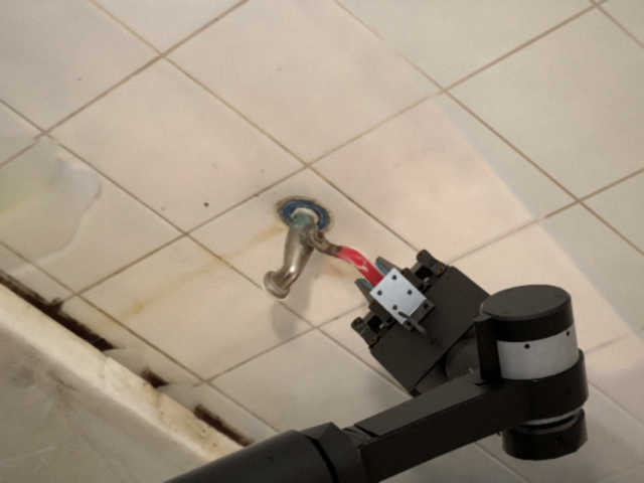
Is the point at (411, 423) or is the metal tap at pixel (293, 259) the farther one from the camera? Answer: I think the metal tap at pixel (293, 259).
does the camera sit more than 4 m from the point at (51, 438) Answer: nope
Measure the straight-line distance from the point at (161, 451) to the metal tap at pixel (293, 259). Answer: I get 0.35 m.
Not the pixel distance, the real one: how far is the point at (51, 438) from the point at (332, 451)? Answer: Best guess: 0.75 m.
